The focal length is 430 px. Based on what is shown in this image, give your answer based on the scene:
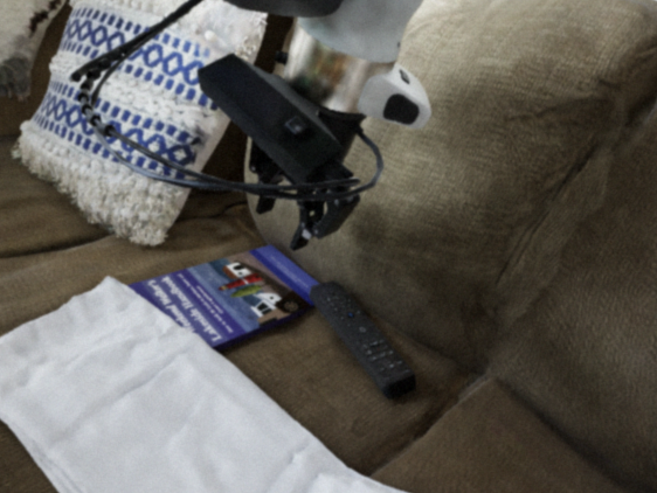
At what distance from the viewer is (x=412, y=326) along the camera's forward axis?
1.878ft

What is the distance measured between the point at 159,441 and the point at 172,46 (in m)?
0.56

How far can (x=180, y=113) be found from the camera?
640mm

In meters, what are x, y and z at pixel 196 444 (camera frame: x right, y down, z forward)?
(-0.119, 0.180, 0.391)

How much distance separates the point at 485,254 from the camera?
1.649ft

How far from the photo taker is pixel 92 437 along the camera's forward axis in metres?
0.38

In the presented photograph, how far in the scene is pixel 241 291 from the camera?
58.0 centimetres

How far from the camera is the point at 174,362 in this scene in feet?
1.46

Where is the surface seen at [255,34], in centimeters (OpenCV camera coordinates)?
(-10.8, -31.5, 63.2)

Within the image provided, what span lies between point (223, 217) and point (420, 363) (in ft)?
1.43

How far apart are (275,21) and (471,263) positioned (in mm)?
546

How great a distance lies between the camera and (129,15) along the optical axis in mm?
690

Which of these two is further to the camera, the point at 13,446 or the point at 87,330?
the point at 87,330

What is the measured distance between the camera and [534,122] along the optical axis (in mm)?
470

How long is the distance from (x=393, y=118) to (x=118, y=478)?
380mm

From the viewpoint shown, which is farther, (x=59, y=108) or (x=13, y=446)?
(x=59, y=108)

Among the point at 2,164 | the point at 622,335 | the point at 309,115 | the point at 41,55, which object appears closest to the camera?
the point at 309,115

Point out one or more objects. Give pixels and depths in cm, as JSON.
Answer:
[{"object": "remote control", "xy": [365, 344], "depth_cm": 51.7}]
